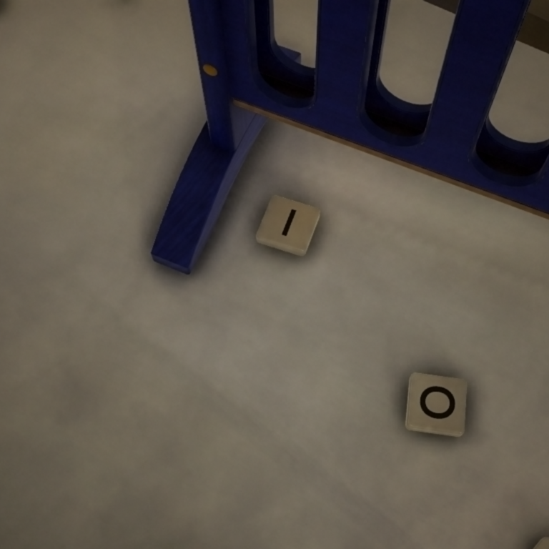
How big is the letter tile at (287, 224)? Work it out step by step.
Real size ≈ 1.9 cm
Opposite edges: (263, 217), (312, 233)
Size in the image = sqrt((312 - 263)^2 + (233 - 217)^2) = 52 px
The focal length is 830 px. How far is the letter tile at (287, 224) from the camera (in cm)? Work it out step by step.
Depth = focal length * real size / size in the image = 830 * 1.9 / 52 = 30.3 cm
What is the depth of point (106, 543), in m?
0.258
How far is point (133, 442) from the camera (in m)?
0.271
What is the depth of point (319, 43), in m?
0.223
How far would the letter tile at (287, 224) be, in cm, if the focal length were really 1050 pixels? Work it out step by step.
Depth = focal length * real size / size in the image = 1050 * 1.9 / 52 = 38.4 cm
